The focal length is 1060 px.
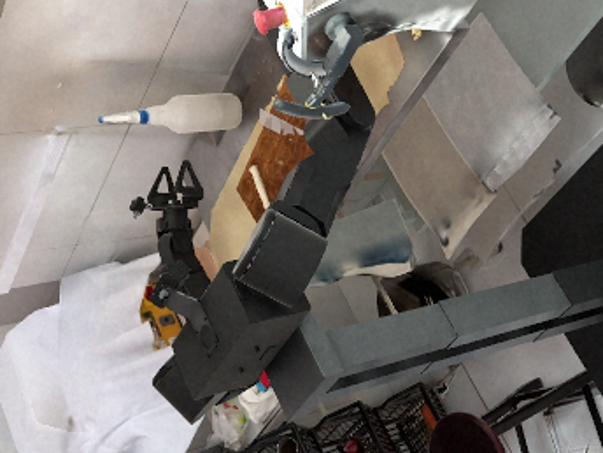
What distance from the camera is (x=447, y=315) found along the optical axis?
1.902 metres

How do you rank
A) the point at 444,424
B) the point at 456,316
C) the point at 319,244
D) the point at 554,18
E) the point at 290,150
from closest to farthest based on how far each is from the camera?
1. the point at 319,244
2. the point at 456,316
3. the point at 290,150
4. the point at 554,18
5. the point at 444,424

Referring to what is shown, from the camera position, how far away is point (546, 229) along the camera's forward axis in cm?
254.5

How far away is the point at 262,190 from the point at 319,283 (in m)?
0.327

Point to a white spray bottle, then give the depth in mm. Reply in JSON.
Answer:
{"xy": [195, 120], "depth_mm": 2389}

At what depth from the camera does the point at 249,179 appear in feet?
7.981

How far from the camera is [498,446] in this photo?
2483mm

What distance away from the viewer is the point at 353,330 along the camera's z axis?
5.887 ft

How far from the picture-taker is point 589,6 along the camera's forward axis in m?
2.352

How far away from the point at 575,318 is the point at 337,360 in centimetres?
67.6

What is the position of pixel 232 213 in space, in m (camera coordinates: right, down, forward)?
(-0.166, -0.032, 2.561)

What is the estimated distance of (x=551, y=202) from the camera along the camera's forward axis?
251.9 cm

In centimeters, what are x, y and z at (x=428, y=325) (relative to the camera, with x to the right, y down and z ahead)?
(22.4, 17.5, 187.1)

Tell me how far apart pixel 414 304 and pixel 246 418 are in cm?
69.4

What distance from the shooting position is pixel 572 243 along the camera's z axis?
8.145 ft

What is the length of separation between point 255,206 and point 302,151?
239 mm

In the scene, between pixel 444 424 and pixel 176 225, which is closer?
pixel 176 225

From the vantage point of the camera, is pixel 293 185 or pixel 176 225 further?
pixel 176 225
